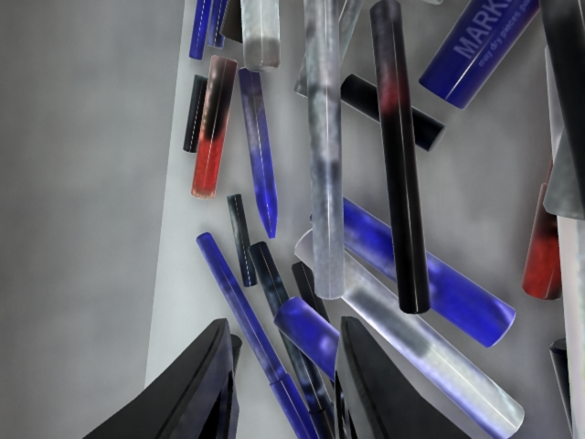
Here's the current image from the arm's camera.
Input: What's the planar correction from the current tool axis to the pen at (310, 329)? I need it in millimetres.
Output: Shift 10mm to the right and 45mm down.
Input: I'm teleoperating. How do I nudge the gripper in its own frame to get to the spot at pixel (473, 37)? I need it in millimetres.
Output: The gripper should go 56mm to the right, 63mm up and 59mm forward.
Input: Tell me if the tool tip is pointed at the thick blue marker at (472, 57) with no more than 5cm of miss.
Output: nope
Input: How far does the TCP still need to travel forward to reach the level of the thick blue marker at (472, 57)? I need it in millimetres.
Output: 58mm in the pointing direction.
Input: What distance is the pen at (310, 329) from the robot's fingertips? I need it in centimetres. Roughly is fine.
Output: About 7cm.
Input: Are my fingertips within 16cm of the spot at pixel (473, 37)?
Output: yep
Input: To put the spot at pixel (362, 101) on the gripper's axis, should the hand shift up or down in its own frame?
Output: The gripper should go up.
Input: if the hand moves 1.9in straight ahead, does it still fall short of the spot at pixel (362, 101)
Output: yep
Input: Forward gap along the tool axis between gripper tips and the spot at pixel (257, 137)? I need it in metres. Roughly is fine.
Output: 0.10m ahead.
